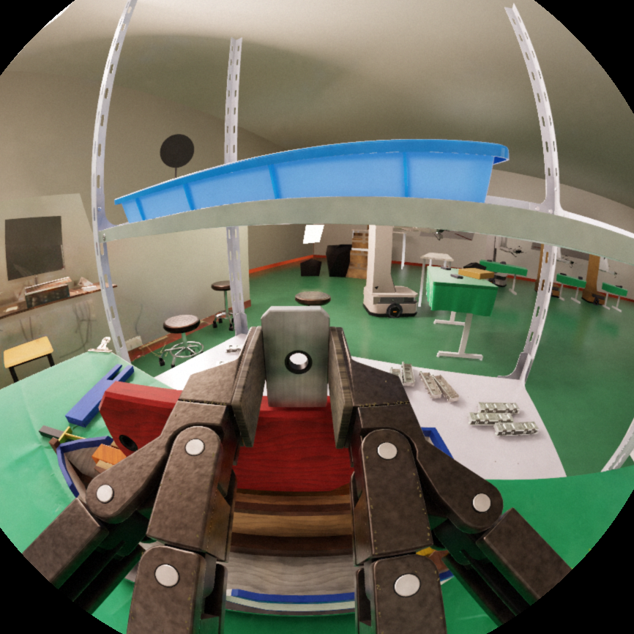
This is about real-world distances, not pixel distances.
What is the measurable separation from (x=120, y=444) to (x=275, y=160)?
245 millimetres

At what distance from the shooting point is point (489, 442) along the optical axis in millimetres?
409

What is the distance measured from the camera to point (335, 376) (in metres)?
0.071

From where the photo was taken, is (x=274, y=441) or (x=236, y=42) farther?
(x=236, y=42)

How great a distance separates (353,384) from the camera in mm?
63

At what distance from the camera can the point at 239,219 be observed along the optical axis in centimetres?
24.8

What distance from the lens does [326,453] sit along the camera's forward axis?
0.100 metres

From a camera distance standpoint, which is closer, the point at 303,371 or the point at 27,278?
the point at 303,371

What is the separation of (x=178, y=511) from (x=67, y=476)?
0.174 meters

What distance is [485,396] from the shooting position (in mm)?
565

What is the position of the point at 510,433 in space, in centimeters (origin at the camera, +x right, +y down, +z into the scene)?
(41.2, 25.2, 41.3)

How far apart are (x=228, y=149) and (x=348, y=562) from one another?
1.001 m

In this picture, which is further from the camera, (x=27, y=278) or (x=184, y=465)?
(x=27, y=278)

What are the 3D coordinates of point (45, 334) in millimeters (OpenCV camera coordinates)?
(-1749, 151, 1032)

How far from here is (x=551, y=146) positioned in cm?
38.1

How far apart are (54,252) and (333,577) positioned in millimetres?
1872

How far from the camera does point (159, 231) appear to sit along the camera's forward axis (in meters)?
0.302
